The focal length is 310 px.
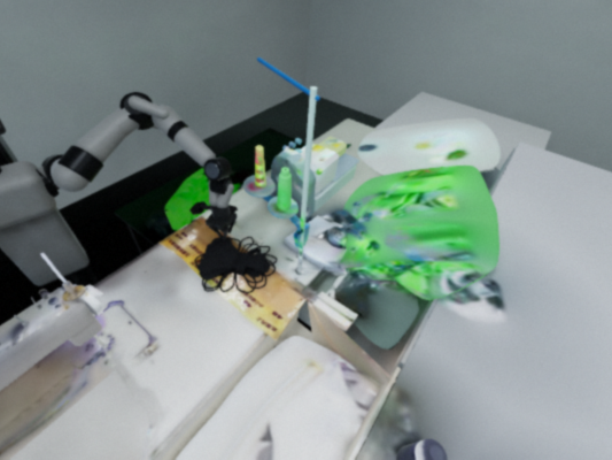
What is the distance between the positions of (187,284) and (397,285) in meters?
0.706

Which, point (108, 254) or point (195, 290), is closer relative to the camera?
point (195, 290)

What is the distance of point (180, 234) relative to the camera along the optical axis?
1.150 metres

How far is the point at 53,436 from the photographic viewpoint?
699 millimetres

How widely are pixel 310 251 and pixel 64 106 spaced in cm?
195.5

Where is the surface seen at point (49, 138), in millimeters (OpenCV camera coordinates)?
(-1642, -586, 1960)

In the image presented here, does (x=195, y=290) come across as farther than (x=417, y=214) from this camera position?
No

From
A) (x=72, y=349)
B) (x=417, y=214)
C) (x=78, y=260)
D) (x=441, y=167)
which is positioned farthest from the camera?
(x=441, y=167)

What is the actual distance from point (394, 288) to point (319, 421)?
47.4 centimetres

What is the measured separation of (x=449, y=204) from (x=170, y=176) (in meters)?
2.158

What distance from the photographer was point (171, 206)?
155.7cm

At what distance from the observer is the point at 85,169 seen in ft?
2.677

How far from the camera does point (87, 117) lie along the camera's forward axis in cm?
208.4

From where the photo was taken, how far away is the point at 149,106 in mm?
866

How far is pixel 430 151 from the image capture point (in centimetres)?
168.4

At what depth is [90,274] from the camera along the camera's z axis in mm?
1267

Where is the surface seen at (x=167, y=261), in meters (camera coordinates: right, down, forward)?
(-0.479, 0.109, 1.065)
